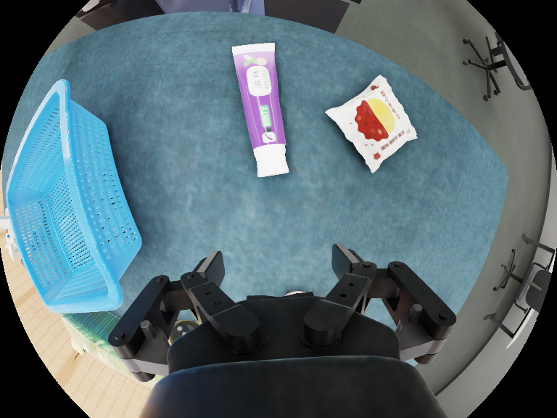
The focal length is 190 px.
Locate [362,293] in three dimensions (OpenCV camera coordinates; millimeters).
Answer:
(35, 36, 71)

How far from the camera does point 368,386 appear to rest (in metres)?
0.02

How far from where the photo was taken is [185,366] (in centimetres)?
4.1

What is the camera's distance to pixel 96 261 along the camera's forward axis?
117 millimetres

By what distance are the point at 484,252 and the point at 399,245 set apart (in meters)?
0.31

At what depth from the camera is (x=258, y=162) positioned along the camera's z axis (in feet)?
0.62

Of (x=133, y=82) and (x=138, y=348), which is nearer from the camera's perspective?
(x=138, y=348)

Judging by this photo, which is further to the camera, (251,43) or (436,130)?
(436,130)

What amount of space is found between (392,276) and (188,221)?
0.22m

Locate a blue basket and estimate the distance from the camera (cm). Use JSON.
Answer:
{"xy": [98, 295], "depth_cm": 13.3}

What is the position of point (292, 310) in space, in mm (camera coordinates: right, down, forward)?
(6, 41, 71)

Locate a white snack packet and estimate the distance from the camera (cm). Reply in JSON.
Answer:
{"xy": [380, 118], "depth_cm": 18.2}

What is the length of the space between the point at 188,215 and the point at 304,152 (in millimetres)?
158

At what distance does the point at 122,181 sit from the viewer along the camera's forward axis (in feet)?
0.69

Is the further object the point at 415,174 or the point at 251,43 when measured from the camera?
the point at 415,174

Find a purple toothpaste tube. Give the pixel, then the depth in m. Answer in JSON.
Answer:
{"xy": [257, 90], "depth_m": 0.170}

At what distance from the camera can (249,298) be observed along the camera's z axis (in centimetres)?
8.2

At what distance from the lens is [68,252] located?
225mm

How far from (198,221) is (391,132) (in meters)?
0.25

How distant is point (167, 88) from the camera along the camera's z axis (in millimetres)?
186
